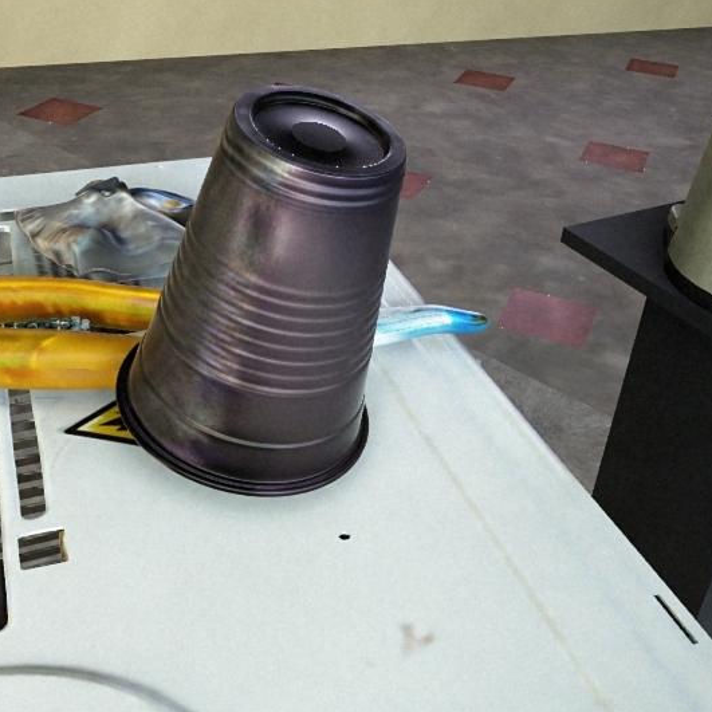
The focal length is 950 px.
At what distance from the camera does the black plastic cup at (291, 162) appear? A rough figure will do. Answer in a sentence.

Seen from the camera, the black plastic cup at (291, 162) lies at a depth of 22 cm.

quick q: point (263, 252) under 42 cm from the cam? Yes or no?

yes

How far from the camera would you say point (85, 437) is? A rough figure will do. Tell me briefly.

The distance from the camera to point (85, 437) is 29 cm.

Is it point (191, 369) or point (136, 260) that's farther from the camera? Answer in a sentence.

Of point (191, 369) and point (136, 260), the one sitting further away is point (136, 260).

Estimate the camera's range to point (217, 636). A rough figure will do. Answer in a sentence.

The estimated depth of point (217, 636) from the camera is 23 cm.

